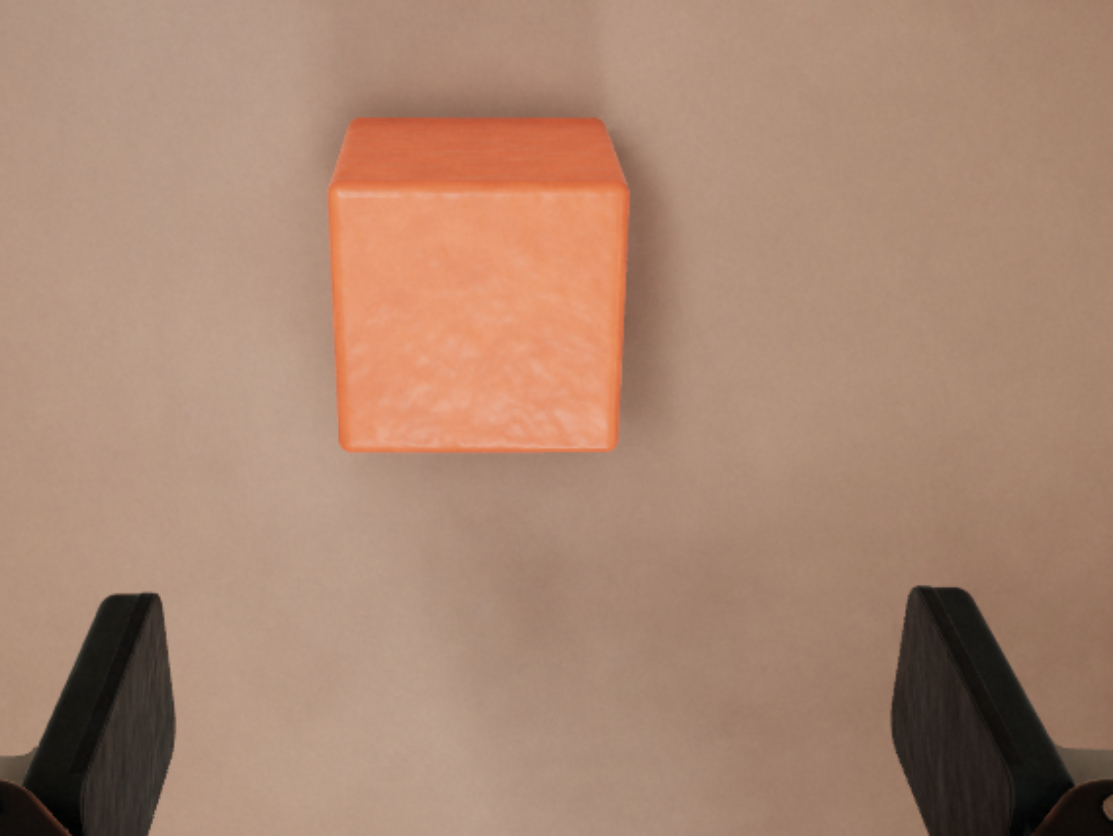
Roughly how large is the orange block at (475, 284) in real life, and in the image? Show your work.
Real size ≈ 5.1 cm
Opposite edges: (330, 284), (625, 284)
Apparent size = 625 − 330 = 295 px
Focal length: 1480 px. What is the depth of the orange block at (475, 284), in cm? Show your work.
Depth = focal length × real size / apparent size = 1480 × 5.1 / 295 = 25.6 cm
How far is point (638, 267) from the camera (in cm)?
30.7
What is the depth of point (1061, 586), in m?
0.341
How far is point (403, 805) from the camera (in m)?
0.366
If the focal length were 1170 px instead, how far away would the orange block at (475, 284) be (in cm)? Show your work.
Depth = focal length × real size / apparent size = 1170 × 5.1 / 295 = 20.2 cm
